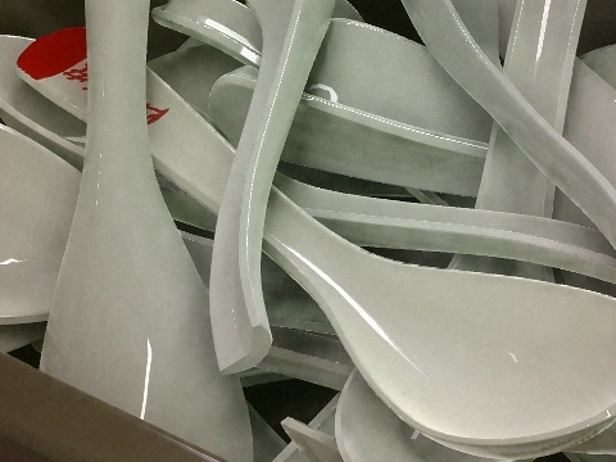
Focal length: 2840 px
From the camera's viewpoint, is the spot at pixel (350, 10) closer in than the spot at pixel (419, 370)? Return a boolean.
False
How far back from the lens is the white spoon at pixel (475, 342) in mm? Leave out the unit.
473
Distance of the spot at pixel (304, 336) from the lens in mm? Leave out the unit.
520
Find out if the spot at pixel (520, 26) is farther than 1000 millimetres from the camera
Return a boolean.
False
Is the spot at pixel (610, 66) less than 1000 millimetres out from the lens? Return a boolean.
True
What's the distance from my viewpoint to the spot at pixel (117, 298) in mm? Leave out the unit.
495
